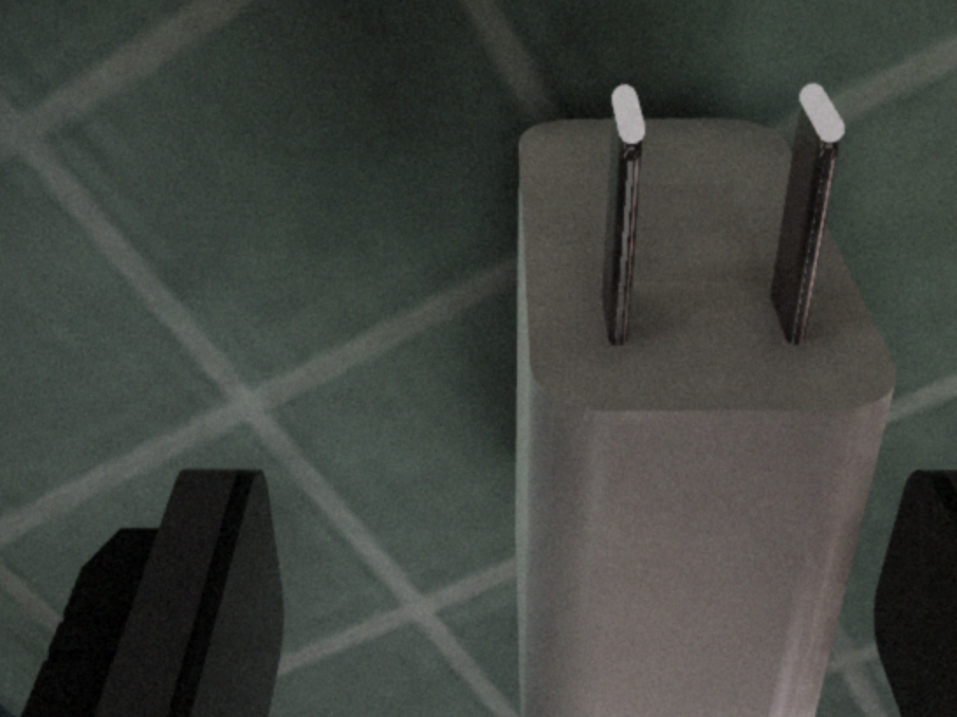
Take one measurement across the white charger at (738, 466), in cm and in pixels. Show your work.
True span: about 2.7 cm
Edge pixels: (515, 466), (874, 466)
Span in the image = 874 - 515 = 359 px
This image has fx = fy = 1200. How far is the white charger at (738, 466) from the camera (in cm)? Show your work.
Depth = focal length * true span / span in the image = 1200 * 2.7 / 359 = 9.0 cm
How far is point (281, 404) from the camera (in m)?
0.143
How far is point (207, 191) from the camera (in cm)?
12.6
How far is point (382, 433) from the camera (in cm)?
14.5
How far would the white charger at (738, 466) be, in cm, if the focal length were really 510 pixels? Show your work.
Depth = focal length * true span / span in the image = 510 * 2.7 / 359 = 3.8 cm
